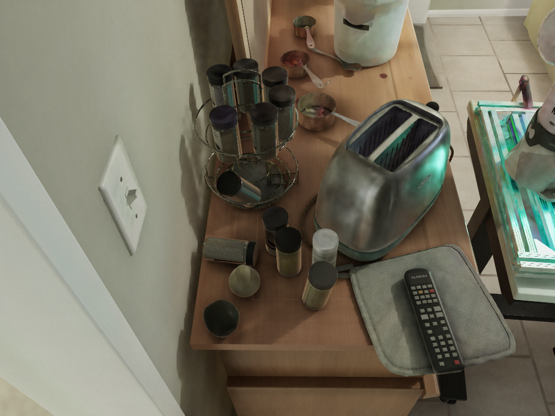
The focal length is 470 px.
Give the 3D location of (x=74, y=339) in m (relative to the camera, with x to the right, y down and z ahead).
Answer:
(-0.179, 0.116, 0.416)

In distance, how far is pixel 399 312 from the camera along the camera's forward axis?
0.76 m

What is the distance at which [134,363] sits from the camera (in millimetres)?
487

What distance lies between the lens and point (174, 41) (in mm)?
695

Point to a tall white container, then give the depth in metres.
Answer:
(376, 43), 1.113 metres

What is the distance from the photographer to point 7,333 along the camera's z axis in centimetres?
40.9

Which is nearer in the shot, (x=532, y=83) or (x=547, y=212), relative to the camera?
(x=547, y=212)

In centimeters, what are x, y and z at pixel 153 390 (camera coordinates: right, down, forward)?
(-14.7, 21.6, 55.5)

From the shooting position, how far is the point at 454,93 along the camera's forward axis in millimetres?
2450

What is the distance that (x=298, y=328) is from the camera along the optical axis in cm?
75.6

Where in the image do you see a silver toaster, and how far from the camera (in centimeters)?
[380, 183], 70.5 centimeters

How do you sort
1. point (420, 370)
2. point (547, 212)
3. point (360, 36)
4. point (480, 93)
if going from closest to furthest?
point (420, 370) → point (547, 212) → point (360, 36) → point (480, 93)

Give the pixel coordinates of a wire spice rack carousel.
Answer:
[265,171]

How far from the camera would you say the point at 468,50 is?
2682 millimetres

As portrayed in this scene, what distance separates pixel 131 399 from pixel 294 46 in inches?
38.36

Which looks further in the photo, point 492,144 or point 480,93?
point 480,93

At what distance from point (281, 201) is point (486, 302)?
1.320 feet

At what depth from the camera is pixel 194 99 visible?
843 millimetres

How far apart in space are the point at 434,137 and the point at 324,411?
2.310ft

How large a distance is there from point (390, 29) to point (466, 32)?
6.591 feet

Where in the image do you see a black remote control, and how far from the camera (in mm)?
(427,314), 729 mm
